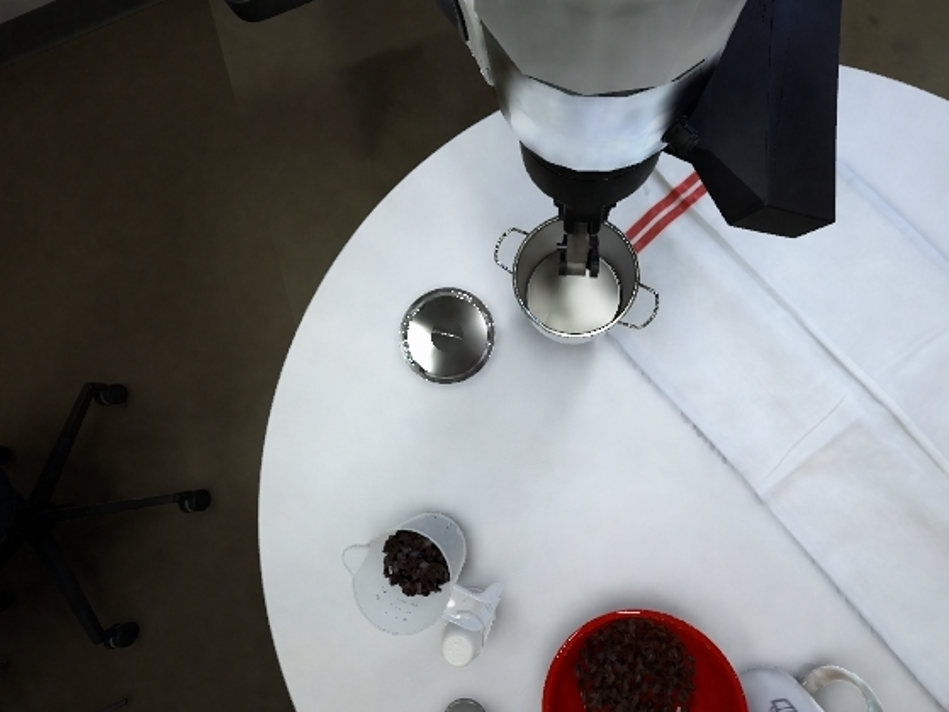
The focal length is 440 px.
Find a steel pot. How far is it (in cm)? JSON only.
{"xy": [567, 305], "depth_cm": 40.0}
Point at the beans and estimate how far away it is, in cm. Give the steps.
Location: (603, 666)
Endpoints: (575, 673), (695, 673)
Apparent size = 695 - 575 = 120 px
Actual size ≈ 10.5 cm
Depth = focal length * actual size / apparent size = 440 * 10.5 / 120 = 38.5 cm
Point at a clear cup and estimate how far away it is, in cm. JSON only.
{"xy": [477, 607], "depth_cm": 36.5}
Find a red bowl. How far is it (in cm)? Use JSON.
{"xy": [712, 678], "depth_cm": 37.7}
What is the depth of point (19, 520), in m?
1.08
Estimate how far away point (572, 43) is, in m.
0.12
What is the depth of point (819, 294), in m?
0.42
